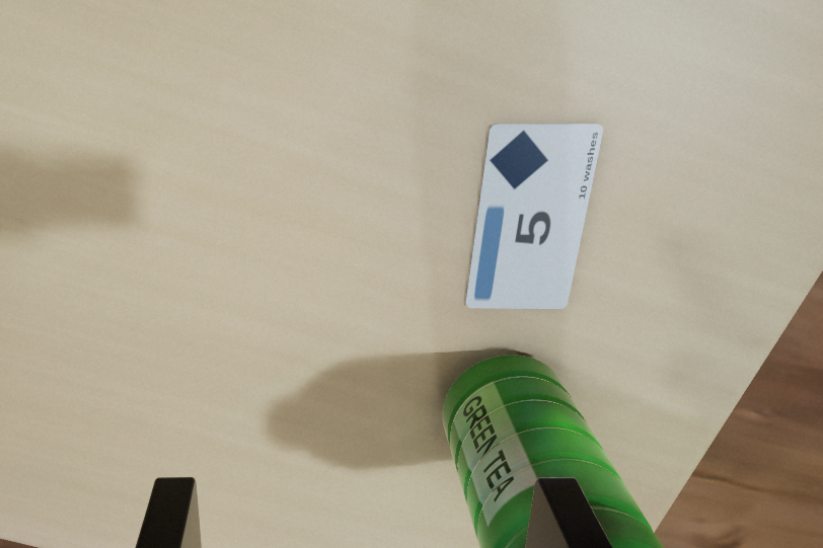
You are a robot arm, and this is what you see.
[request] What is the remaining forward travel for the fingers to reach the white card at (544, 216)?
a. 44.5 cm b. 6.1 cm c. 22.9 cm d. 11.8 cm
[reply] c
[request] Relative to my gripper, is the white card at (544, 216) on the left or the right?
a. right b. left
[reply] a
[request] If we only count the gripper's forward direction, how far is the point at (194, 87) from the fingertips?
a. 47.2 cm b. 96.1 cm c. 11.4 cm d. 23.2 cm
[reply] d
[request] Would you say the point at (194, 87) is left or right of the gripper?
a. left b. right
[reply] a
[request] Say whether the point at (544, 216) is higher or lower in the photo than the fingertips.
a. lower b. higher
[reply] b
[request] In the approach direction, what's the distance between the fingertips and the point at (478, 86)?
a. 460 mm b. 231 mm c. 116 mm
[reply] b
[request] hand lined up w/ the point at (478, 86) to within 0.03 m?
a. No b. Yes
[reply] a
